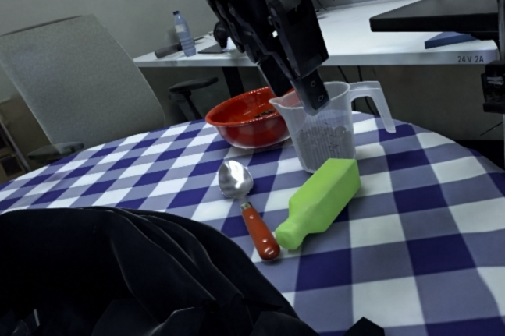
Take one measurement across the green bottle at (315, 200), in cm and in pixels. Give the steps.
True span: about 4.3 cm
Opposite edges: (301, 186), (334, 219)
Apparent span = sqrt((334 - 301)^2 + (219 - 186)^2) = 47 px
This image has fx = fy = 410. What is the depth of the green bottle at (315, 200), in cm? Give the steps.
Distance = focal length * true span / apparent span = 410 * 4.3 / 47 = 37.5 cm
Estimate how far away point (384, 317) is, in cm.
26.6
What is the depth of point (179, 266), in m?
0.20
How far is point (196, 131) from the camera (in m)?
0.75
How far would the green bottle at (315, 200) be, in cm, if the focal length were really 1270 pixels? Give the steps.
Distance = focal length * true span / apparent span = 1270 * 4.3 / 47 = 116.2 cm
